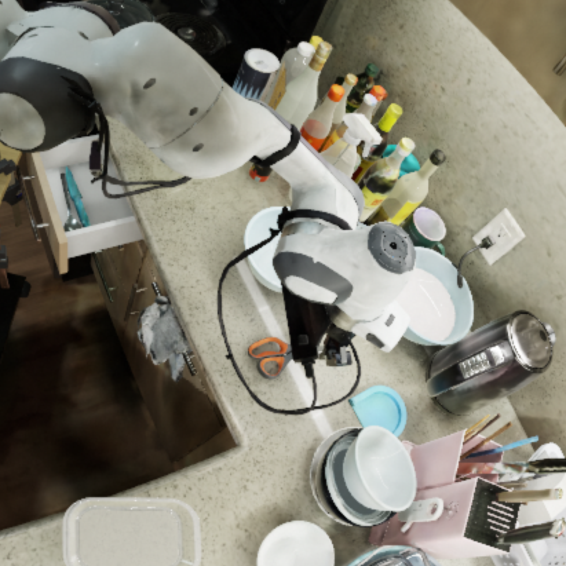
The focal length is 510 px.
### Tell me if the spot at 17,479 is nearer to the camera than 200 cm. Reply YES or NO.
YES

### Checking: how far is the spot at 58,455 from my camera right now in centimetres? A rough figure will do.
Maybe 144 cm.

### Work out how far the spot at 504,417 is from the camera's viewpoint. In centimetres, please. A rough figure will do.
Around 105 cm.

